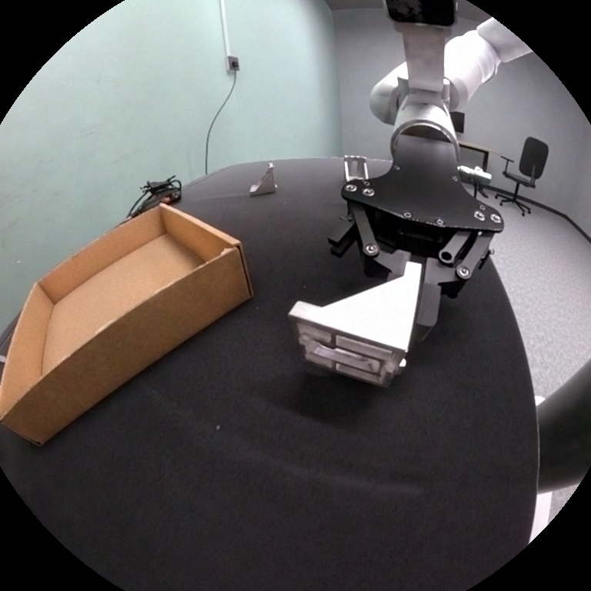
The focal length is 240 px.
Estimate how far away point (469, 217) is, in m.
0.087
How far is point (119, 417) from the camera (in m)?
0.093
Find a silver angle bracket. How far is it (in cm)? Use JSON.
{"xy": [344, 325], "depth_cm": 7.1}
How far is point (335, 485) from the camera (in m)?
0.070
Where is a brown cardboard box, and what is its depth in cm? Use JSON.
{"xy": [112, 283], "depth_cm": 19.5}
